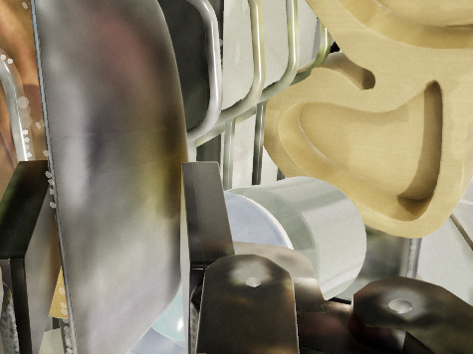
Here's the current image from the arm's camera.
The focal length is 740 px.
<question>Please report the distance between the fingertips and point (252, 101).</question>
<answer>0.153 meters</answer>
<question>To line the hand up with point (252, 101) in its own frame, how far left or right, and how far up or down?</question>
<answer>right by 0.045 meters, then down by 0.027 meters</answer>
